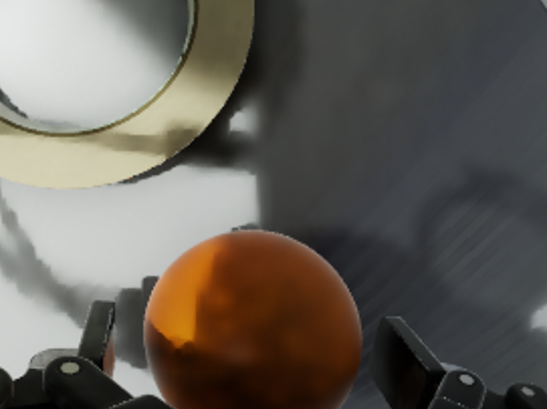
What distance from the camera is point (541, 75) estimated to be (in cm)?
19.7

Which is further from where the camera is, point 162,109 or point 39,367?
point 162,109

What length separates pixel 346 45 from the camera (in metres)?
0.178

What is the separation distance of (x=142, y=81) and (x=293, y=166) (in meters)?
0.060

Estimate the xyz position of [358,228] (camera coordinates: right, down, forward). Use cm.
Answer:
(3.2, 0.9, 19.5)

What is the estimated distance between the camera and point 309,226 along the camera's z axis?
19.1 centimetres

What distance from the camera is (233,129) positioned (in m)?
0.176

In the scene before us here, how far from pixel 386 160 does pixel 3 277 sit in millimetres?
150

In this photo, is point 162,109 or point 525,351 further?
point 525,351

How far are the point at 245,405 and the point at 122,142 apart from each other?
0.086m

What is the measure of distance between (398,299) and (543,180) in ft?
0.281

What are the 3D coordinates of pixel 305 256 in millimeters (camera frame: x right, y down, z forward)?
(9, 15, 145)

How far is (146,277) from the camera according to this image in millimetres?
182

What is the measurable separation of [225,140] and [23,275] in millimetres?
89

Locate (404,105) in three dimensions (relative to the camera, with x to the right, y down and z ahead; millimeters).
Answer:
(50, -37, 188)

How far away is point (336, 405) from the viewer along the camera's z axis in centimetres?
13.9

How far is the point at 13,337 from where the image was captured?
17.6 centimetres

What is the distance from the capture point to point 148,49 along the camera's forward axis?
0.164 meters

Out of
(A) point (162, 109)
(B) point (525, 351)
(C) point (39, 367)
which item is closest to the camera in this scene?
(C) point (39, 367)

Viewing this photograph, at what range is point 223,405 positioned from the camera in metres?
0.124

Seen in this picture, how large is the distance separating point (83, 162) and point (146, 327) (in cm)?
5.5

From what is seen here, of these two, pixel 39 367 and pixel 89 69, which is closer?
pixel 39 367

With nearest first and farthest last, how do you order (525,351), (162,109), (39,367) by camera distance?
(39,367) → (162,109) → (525,351)
